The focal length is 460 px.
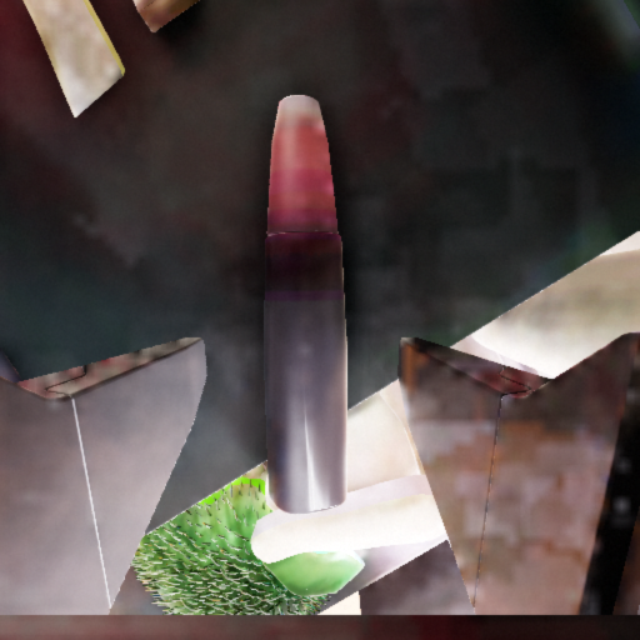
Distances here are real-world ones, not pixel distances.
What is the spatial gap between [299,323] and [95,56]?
90mm

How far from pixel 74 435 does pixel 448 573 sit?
616 mm

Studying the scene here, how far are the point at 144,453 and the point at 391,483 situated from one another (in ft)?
0.982

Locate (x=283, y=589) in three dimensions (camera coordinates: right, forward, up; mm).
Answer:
(-35, 437, -258)

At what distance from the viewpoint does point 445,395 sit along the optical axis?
80 mm

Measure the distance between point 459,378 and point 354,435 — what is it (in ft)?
1.143

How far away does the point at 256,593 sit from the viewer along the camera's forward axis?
0.435m

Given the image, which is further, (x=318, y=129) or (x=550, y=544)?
(x=318, y=129)

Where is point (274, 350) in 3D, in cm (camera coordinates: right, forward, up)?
(-1.2, 11.8, -0.8)

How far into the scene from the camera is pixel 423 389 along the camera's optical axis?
0.298 feet

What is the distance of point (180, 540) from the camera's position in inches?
17.84

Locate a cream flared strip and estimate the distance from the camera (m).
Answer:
(69, 29), 0.118 m

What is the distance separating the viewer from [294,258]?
0.114m

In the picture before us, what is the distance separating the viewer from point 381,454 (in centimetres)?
38.9

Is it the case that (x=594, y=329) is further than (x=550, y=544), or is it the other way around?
(x=594, y=329)

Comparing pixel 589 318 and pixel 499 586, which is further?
pixel 589 318

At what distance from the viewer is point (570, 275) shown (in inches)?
8.83

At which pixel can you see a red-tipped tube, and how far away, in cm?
(311, 414), 11.7 cm

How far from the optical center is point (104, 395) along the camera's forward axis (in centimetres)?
6.8
